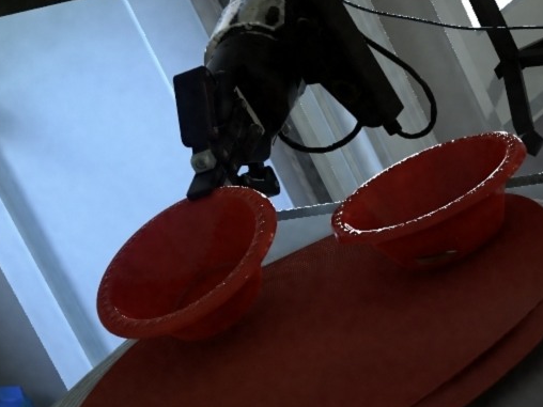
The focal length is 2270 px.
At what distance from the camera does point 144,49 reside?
3257 millimetres

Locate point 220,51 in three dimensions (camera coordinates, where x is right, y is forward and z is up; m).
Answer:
(-0.040, 1.798, 0.120)

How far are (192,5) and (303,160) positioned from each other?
0.908 ft

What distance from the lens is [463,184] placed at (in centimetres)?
163.3

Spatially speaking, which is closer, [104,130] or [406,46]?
[406,46]

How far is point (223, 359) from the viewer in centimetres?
160.5

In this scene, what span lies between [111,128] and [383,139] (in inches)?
19.10

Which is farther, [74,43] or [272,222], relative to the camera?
[74,43]

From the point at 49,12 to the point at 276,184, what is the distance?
1623mm

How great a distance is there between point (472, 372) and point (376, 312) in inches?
6.62

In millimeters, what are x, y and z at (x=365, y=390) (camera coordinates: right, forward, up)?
(60, 1443, -119)

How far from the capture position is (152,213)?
3.445 m

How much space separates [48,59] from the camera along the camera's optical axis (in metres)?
3.399

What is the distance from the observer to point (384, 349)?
1.486 meters

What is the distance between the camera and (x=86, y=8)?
328.6cm

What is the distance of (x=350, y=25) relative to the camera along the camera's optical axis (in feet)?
5.814

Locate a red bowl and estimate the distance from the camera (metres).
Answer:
(454, 192), 1.637 metres

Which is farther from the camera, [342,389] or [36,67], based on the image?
[36,67]
